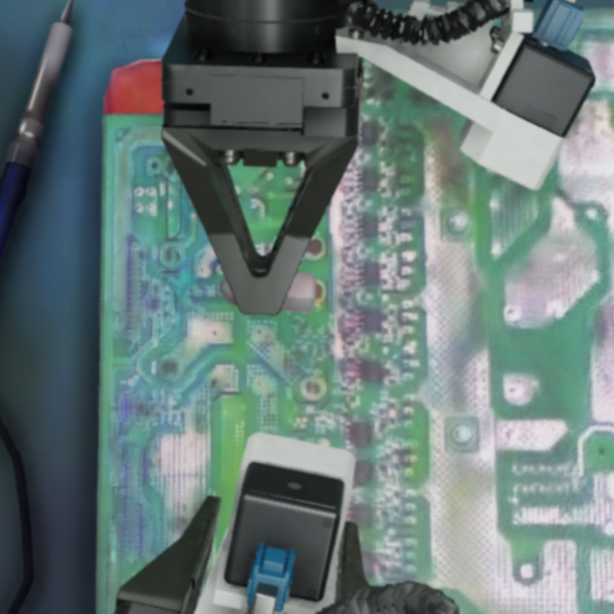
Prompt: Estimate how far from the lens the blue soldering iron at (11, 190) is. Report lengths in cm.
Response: 99.8 cm

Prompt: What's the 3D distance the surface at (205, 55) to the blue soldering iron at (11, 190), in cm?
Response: 27.7 cm

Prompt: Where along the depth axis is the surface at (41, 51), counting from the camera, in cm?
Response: 103.0 cm

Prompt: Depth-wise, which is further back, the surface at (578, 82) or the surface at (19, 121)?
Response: the surface at (19, 121)

